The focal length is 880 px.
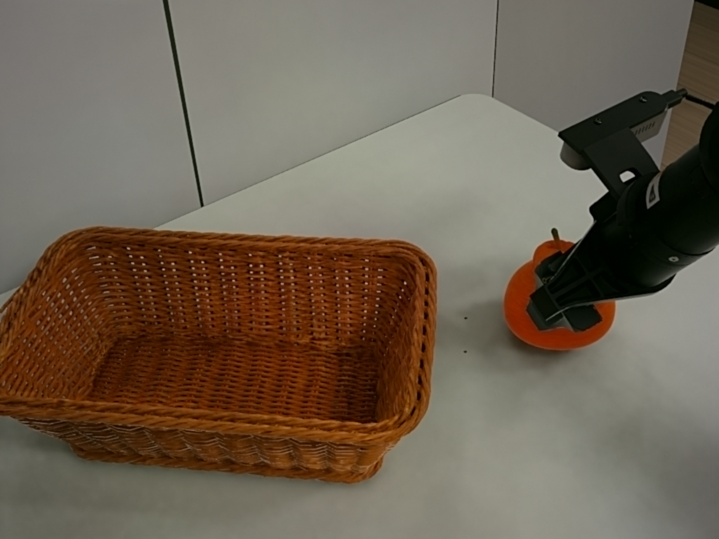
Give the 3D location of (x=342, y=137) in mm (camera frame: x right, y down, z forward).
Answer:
(-18, -143, 956)

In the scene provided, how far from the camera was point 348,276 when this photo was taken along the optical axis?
0.676 m

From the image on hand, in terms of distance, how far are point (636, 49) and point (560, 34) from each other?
180mm

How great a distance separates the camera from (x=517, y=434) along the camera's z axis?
64.4 centimetres

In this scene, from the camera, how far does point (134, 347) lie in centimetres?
70.8

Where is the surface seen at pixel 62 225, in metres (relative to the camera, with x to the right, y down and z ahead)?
(-0.269, -0.040, 0.792)

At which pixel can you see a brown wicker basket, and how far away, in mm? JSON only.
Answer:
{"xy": [328, 450], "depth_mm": 561}

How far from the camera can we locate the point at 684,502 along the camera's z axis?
1.951ft

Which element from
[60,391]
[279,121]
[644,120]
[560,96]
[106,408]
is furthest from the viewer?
[560,96]

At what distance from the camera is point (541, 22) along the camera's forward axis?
106.8 cm

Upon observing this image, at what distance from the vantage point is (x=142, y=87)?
0.774 m

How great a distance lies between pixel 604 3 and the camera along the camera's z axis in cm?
112.9

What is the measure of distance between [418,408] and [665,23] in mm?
913

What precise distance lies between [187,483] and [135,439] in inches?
2.39

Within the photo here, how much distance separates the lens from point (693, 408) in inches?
25.90

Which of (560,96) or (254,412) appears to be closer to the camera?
(254,412)

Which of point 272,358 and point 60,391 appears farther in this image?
point 272,358

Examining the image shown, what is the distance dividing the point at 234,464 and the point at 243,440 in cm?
6.8
